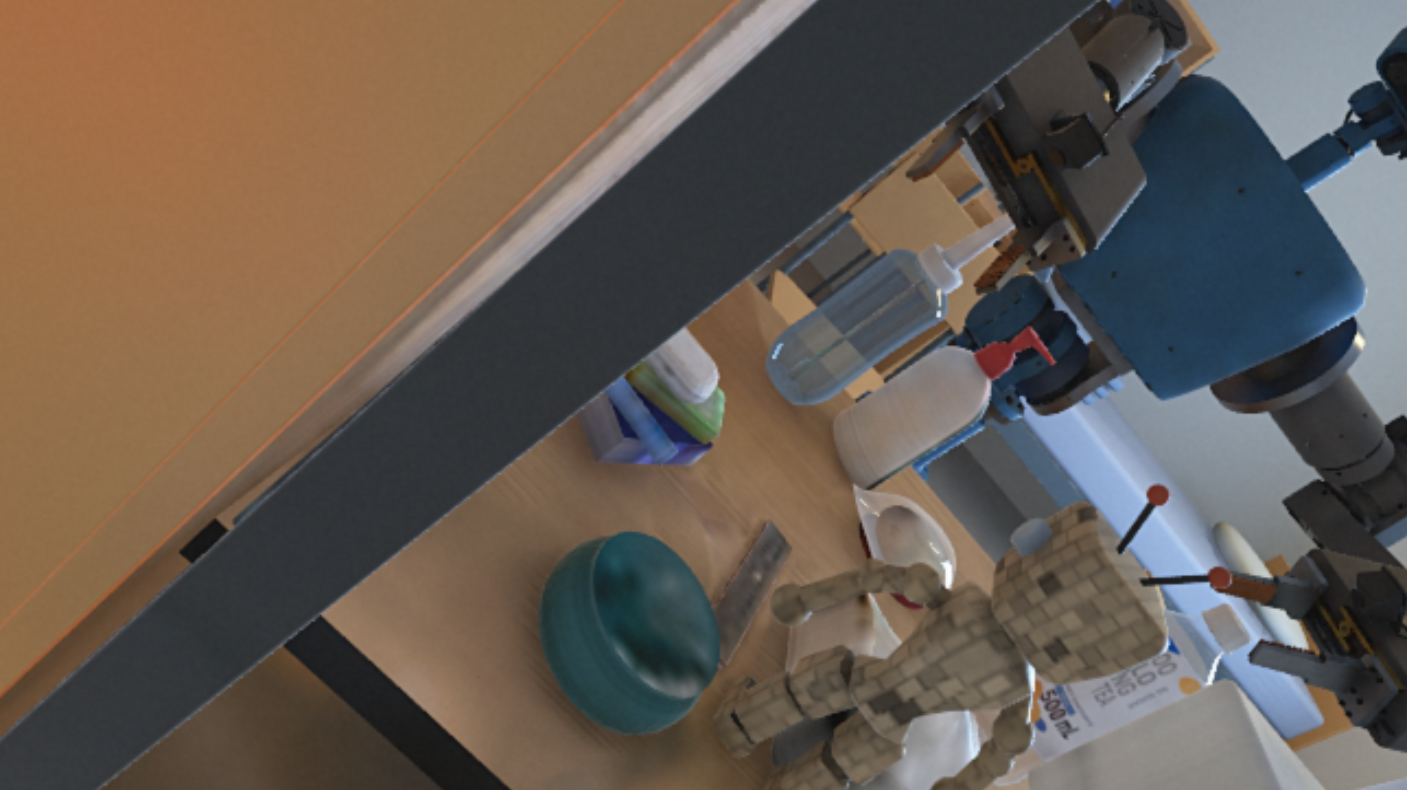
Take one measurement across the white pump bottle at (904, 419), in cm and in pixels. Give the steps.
True size ≈ 13.9 cm
Edges: (842, 461), (979, 370)
Apparent size = √((979 - 842)² + (461 - 370)²) = 164 px
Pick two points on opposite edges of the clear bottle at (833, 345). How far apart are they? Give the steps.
True size ≈ 15.4 cm
Edges: (776, 387), (927, 277)
Apparent size = √((927 - 776)² + (387 - 277)²) = 187 px
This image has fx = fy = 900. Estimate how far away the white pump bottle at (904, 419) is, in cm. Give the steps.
Depth = focal length × true size / apparent size = 900 × 13.9 / 164 = 76.3 cm
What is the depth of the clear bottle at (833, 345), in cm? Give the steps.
Depth = focal length × true size / apparent size = 900 × 15.4 / 187 = 74.1 cm
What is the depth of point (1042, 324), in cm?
102.2
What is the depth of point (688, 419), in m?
0.533
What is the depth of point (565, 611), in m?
0.379
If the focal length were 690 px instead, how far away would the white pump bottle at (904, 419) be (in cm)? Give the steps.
Depth = focal length × true size / apparent size = 690 × 13.9 / 164 = 58.5 cm
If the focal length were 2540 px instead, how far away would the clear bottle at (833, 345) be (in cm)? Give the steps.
Depth = focal length × true size / apparent size = 2540 × 15.4 / 187 = 209.2 cm
